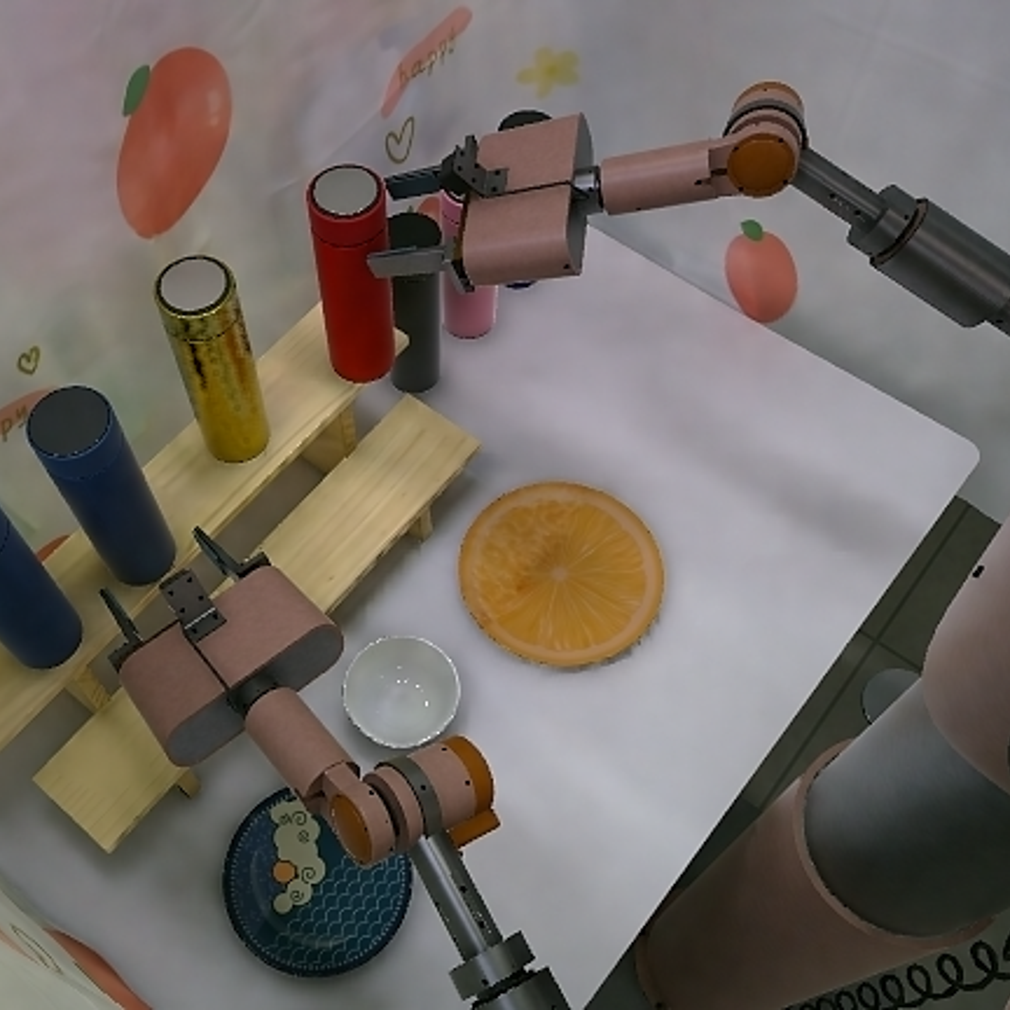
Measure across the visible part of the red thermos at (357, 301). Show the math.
Actual size ≈ 6.3 cm
Edges: (322, 307), (392, 297)
Size in pixels = √((392 − 322)² + (307 − 297)²) = 71 px
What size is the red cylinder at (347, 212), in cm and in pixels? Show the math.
Actual size ≈ 7.0 cm
Edges: (343, 164), (350, 247)
Size in pixels = √((350 − 343)² + (247 − 164)²) = 83 px
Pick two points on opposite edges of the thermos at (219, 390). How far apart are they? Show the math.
Actual size ≈ 6.2 cm
Edges: (189, 398), (259, 381)
Size in pixels = √((259 − 189)² + (398 − 381)²) = 72 px
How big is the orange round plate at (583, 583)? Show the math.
Actual size ≈ 20.8 cm
Edges: (458, 573), (663, 573)
Size in pixels = 663 − 458 = 205 px
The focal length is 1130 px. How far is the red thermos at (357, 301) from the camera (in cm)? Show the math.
Depth = focal length × actual size / size in pixels = 1130 × 6.3 / 71 = 100.3 cm
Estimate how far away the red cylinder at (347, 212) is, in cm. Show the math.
Depth = focal length × actual size / size in pixels = 1130 × 7.0 / 83 = 95.3 cm
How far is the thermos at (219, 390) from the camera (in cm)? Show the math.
Depth = focal length × actual size / size in pixels = 1130 × 6.2 / 72 = 97.3 cm
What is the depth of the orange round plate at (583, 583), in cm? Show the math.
Depth = focal length × actual size / size in pixels = 1130 × 20.8 / 205 = 114.7 cm
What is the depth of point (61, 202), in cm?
84.2
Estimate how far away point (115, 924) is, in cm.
102.3
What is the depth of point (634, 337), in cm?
130.9
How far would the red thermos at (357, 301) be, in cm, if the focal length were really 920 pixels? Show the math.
Depth = focal length × actual size / size in pixels = 920 × 6.3 / 71 = 81.6 cm
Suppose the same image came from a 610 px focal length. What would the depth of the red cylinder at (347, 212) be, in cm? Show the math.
Depth = focal length × actual size / size in pixels = 610 × 7.0 / 83 = 51.4 cm
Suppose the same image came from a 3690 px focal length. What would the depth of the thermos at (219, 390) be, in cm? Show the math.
Depth = focal length × actual size / size in pixels = 3690 × 6.2 / 72 = 317.8 cm
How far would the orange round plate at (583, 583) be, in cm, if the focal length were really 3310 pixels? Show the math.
Depth = focal length × actual size / size in pixels = 3310 × 20.8 / 205 = 335.8 cm
